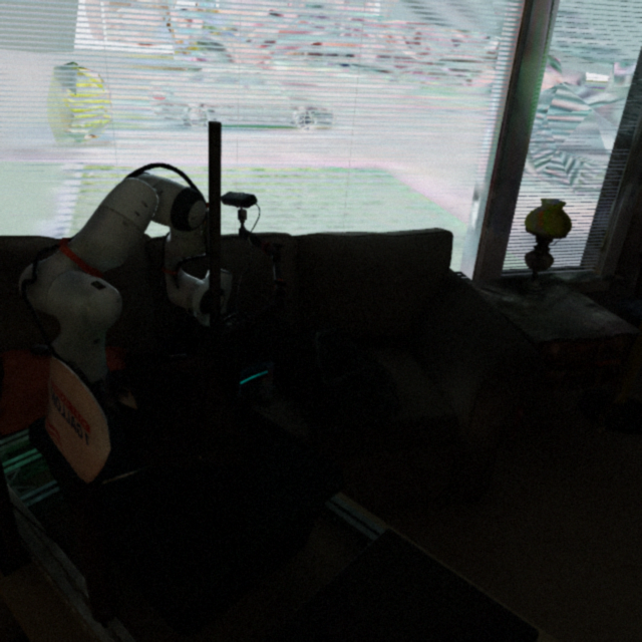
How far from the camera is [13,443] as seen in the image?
1294 mm

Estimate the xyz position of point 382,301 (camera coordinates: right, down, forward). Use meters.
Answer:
(0.258, -0.082, 2.387)

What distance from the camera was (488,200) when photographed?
2819 millimetres

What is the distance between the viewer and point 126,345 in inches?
85.11

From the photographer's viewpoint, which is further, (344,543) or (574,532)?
(574,532)

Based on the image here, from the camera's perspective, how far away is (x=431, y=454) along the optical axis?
208.3 centimetres

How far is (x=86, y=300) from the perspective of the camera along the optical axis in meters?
1.126

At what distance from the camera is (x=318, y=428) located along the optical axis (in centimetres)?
192.9

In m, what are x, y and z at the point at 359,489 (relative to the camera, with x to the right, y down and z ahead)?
(0.140, 0.608, 2.062)

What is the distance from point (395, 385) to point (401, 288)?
584 millimetres

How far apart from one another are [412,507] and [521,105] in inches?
72.43

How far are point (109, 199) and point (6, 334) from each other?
109.0cm

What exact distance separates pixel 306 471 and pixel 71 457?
40.0cm

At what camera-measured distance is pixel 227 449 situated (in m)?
0.989

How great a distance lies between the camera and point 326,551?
1.124 metres

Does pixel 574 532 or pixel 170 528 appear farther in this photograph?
pixel 574 532
